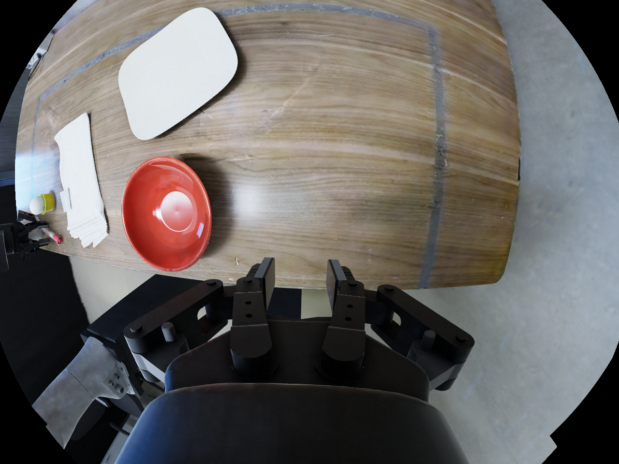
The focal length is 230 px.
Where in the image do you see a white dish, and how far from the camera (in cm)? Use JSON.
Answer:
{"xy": [175, 93], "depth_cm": 27.1}

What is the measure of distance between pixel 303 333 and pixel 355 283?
0.150 feet

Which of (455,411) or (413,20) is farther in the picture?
(455,411)

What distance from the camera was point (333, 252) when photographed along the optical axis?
34.1cm

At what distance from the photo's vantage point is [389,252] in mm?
343

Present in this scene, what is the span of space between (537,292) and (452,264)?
7.96 inches

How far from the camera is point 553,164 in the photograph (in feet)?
0.737

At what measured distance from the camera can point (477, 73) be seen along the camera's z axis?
26.7 cm

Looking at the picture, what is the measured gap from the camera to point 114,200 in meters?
0.312

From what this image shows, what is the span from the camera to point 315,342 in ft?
0.232

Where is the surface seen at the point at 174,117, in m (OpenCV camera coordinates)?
(-0.207, -0.175, 0.273)

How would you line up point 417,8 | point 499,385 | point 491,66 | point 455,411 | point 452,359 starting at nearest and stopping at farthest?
point 452,359, point 417,8, point 491,66, point 499,385, point 455,411

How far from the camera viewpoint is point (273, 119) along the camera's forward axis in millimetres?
293

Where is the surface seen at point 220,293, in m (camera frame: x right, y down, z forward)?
(-0.045, 0.031, 0.104)

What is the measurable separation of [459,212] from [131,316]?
87.7 cm

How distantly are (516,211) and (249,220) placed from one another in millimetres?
521

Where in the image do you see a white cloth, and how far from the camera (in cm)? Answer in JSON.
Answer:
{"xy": [76, 154], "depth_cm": 27.8}

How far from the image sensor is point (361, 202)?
32.4 cm

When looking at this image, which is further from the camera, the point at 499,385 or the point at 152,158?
the point at 499,385

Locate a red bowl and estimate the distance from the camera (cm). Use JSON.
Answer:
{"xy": [161, 187], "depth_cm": 30.1}
